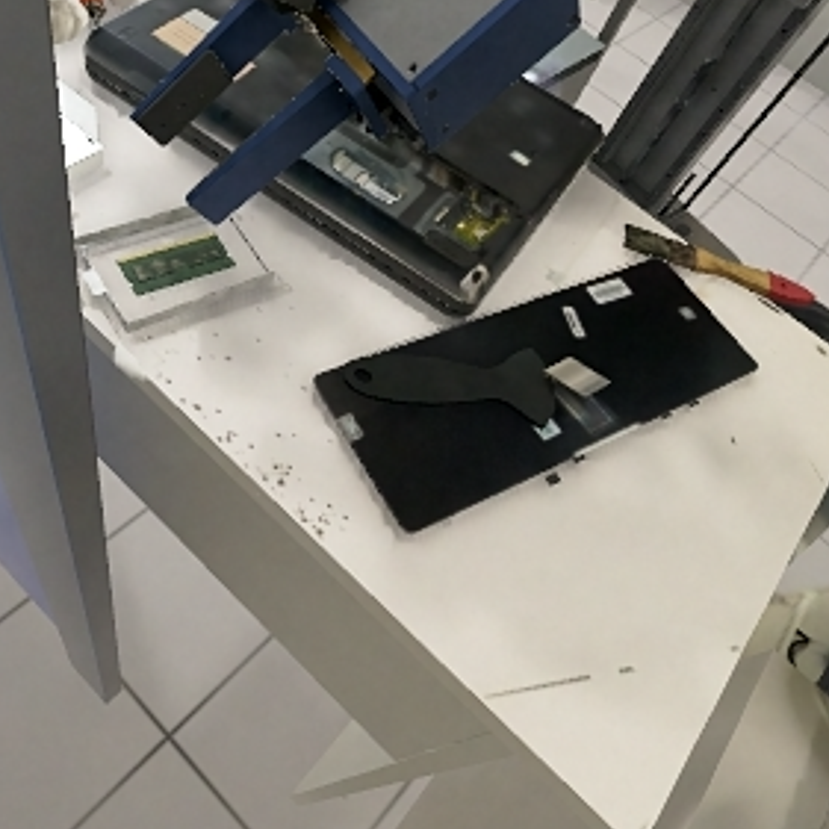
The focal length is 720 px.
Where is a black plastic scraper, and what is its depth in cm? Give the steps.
Position in the image: (444, 387)
Endpoints: (357, 357), (554, 392)
Apparent size = √((554 - 357)² + (392 - 357)²) = 200 px
True size ≈ 12.1 cm
Distance from the camera = focal length × true size / apparent size = 720 × 12.1 / 200 = 43.6 cm
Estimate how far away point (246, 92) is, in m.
0.469
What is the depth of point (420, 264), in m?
0.437
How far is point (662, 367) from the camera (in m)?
0.460
